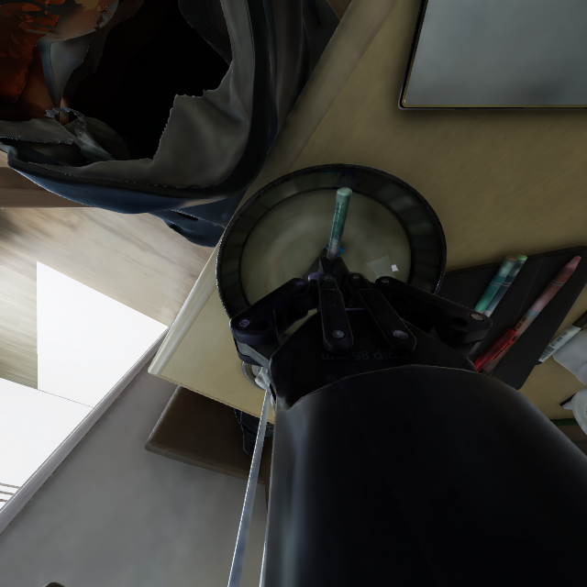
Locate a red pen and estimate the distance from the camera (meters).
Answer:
[481, 360], 0.262 meters

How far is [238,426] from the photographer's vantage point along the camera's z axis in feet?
3.316

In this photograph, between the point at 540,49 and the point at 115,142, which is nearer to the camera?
the point at 540,49

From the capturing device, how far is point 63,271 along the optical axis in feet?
3.769

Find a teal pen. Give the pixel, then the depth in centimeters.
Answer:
[482,302], 21.2 centimeters

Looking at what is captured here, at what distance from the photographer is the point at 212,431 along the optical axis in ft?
3.018

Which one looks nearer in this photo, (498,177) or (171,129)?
(171,129)

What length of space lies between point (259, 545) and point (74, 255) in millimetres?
1786

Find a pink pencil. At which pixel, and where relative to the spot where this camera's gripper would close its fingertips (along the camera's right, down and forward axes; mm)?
(559, 278), offset (245, 10, 23)

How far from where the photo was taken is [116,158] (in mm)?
196

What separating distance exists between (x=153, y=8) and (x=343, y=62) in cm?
17.2

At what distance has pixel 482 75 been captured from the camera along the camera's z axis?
12.1cm

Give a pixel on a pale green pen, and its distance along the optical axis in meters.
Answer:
(339, 219), 0.127 meters

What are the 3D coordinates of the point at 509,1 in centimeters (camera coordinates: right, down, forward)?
(12.4, -16.8, 10.6)

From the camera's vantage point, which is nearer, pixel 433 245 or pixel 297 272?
pixel 433 245

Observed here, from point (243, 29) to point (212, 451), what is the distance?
1236 mm

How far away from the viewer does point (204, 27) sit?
15.9 cm

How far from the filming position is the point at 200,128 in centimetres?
13.4

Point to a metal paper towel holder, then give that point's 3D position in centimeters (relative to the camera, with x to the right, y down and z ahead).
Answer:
(245, 528), at (-4.4, 21.7, 17.0)

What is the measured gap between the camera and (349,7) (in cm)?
12.7

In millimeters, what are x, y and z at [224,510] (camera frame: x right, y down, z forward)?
(-311, 975, 827)

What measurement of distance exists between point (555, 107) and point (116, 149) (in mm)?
381
